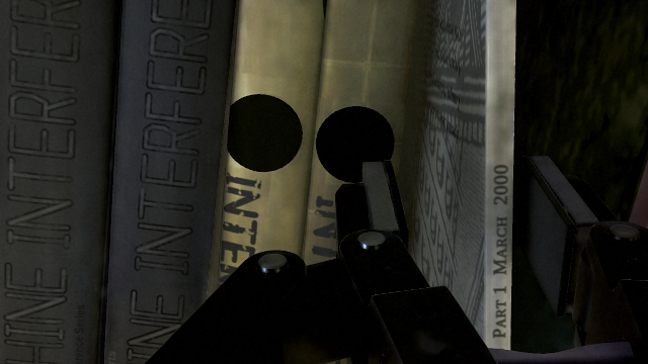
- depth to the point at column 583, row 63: 202 mm.
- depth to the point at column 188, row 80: 210 mm.
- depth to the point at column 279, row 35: 205 mm.
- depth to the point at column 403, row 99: 215 mm.
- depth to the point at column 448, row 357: 88 mm.
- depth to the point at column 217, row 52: 209 mm.
